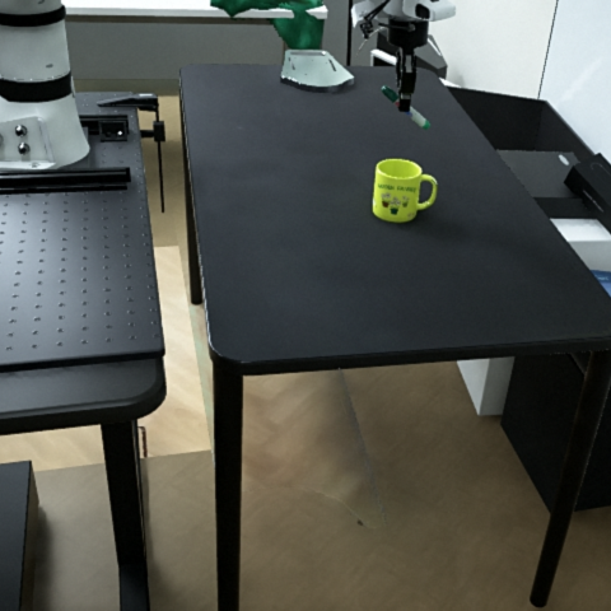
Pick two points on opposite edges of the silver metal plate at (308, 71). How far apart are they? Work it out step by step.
True size ≈ 17.9 cm
Edge pixels: (281, 71), (348, 71)
Size in the image = 348 - 281 = 67 px
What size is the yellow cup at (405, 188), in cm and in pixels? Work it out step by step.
True size ≈ 12.3 cm
Edge pixels: (402, 222), (408, 160)
Size in the image = sqrt((408 - 402)^2 + (222 - 160)^2) = 62 px
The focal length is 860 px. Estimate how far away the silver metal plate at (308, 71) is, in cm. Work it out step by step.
Distance = focal length * true size / size in the image = 860 * 17.9 / 67 = 229.8 cm
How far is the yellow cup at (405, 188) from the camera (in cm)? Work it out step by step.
Distance = focal length * true size / size in the image = 860 * 12.3 / 62 = 170.6 cm
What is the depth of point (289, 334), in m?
1.329
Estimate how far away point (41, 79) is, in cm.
133.4
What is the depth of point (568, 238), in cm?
207.8
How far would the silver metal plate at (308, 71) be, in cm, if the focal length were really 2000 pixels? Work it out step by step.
Distance = focal length * true size / size in the image = 2000 * 17.9 / 67 = 534.3 cm
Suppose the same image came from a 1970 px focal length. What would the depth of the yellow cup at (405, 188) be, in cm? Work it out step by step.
Distance = focal length * true size / size in the image = 1970 * 12.3 / 62 = 390.8 cm
